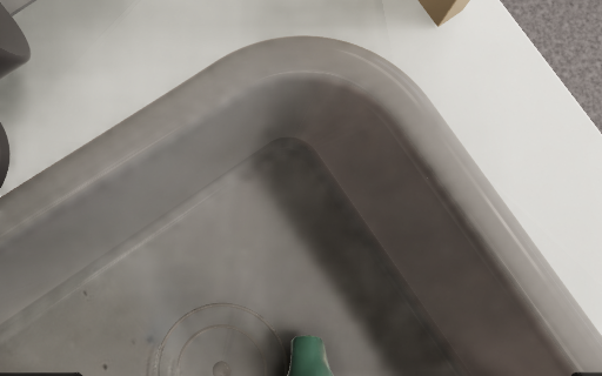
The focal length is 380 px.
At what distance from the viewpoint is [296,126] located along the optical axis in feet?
0.49

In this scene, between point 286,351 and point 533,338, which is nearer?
point 533,338

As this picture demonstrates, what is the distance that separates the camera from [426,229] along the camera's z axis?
12.2 cm

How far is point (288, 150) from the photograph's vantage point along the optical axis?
17.2 cm

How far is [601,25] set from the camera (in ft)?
2.49

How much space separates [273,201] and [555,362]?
0.12 meters

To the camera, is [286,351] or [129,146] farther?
[286,351]

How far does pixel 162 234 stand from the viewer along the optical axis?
0.17m

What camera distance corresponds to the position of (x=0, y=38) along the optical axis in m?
0.07

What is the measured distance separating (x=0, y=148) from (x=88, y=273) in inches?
3.18

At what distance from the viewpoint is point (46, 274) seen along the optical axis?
5.69 inches

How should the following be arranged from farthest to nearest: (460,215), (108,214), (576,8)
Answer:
(576,8) > (108,214) > (460,215)

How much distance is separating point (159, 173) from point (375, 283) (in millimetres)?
103

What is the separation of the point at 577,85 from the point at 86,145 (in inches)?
35.85

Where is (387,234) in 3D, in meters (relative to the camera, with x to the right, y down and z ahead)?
(0.035, 0.019, 0.151)

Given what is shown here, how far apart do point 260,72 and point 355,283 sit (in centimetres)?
10.4

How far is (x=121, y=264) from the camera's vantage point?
0.560 ft

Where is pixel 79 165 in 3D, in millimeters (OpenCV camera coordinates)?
(-61, -6, 103)

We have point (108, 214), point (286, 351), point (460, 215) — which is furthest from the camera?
point (286, 351)

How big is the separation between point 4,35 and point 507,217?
0.12 meters

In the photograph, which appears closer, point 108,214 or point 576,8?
point 108,214

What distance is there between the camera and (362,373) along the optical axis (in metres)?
0.17

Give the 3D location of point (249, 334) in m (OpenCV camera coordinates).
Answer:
(-0.023, 0.065, 0.167)
